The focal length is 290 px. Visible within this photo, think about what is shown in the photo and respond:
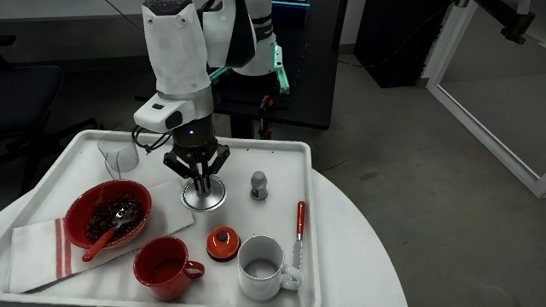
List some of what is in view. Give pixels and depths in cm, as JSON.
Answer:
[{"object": "red bowl", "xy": [84, 204], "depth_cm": 62.8}, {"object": "clear measuring cup", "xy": [119, 142], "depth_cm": 76.2}, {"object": "red handled knife", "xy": [299, 246], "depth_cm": 62.0}, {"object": "office chair", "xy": [26, 109], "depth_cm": 132.5}, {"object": "red mug", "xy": [152, 266], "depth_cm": 56.6}]

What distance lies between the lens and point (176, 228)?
2.092ft

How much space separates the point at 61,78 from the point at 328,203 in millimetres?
1633

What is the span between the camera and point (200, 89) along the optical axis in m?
0.467

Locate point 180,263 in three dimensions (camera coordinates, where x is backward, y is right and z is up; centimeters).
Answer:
(-58.9, -18.5, -21.9)

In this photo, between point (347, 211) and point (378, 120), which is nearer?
point (347, 211)

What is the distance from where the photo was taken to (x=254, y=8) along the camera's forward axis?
2.555 ft

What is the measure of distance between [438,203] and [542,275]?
511 mm

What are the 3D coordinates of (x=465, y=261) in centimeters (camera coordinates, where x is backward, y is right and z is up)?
(-138.8, 90.5, -50.8)

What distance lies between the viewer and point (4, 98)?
4.520ft

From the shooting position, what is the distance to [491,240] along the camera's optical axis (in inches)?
57.96

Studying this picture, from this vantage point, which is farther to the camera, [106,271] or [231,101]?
[231,101]

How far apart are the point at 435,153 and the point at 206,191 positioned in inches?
69.45

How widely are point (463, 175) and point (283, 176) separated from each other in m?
1.514

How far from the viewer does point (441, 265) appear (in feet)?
4.491

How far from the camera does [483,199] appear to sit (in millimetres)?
1649

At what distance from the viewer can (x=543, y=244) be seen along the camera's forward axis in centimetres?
146.5

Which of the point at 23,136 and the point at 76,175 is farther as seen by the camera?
the point at 23,136
